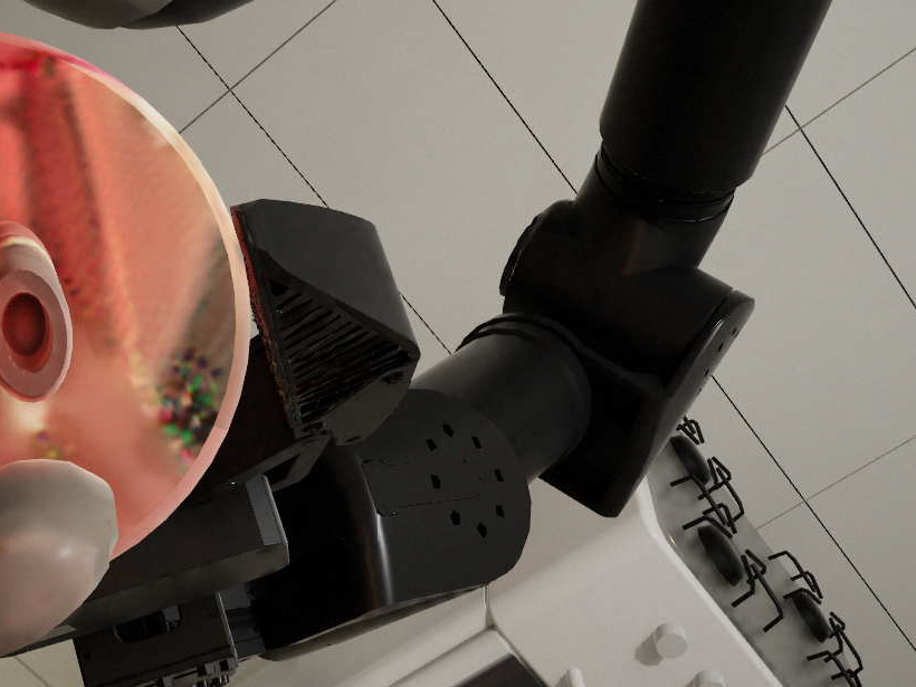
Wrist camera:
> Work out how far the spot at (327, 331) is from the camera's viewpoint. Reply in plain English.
The estimated depth of the spot at (327, 331) from the camera is 20.3 cm.
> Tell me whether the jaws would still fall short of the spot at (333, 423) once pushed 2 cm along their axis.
Yes
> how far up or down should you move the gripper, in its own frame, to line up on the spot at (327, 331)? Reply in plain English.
The end-effector-frame vertical offset from the gripper line to the spot at (327, 331) comes out to 0.1 cm up.
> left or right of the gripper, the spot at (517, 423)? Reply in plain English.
In this image, the spot at (517, 423) sits on the gripper's right.
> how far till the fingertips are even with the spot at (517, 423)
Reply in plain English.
Measured along the approach axis, the fingertips are short of the spot at (517, 423) by 35.7 cm.
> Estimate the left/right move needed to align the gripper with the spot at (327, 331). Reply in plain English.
To be in line with the spot at (327, 331), the fingertips should slide 5.2 cm to the right.
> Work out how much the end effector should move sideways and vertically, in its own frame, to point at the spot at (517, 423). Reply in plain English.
The sideways and vertical offset from the gripper's axis to the spot at (517, 423) is 7.3 cm to the right and 3.6 cm down.
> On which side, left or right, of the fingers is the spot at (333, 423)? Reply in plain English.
With the gripper as reference, the spot at (333, 423) sits to the right.
